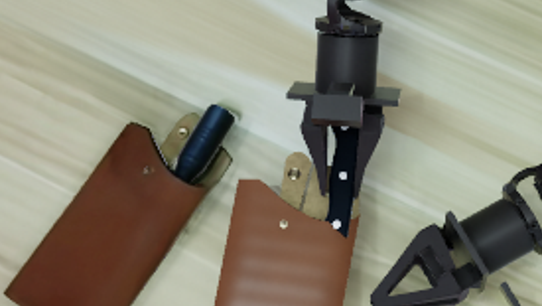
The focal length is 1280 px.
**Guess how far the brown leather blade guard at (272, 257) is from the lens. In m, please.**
1.20 meters

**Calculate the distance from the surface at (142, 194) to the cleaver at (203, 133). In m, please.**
0.09 meters

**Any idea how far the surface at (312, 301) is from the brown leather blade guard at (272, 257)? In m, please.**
0.06 meters

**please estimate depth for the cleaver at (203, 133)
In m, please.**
1.30 meters

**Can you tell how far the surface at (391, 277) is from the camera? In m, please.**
1.17 meters

